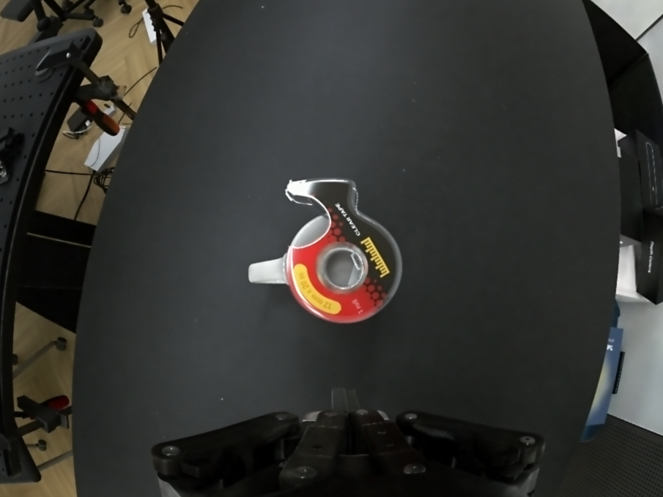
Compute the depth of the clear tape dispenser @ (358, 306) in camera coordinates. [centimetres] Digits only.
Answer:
18.5
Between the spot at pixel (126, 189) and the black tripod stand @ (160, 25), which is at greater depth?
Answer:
black tripod stand @ (160, 25)
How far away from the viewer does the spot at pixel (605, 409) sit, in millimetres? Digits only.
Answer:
511
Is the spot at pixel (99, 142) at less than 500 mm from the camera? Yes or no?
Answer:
No.
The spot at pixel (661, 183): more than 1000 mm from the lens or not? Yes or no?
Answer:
No.
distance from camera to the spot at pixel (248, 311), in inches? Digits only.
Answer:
12.9
